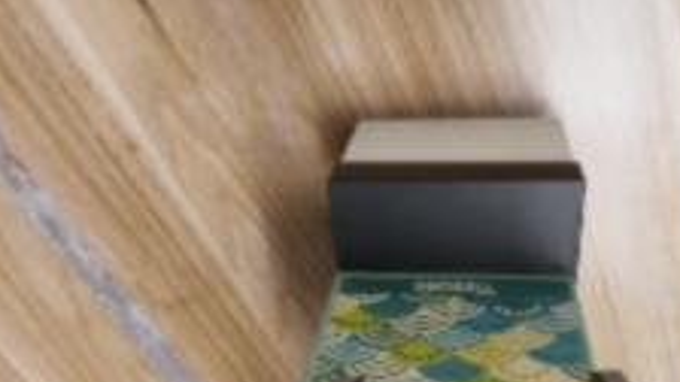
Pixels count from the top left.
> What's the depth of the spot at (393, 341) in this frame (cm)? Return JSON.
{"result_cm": 26.4}
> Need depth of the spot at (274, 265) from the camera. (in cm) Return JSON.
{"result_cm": 41.9}
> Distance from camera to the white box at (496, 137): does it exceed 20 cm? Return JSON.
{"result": true}
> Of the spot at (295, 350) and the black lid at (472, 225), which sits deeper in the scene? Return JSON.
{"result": "spot at (295, 350)"}
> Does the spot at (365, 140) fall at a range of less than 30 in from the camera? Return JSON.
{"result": true}
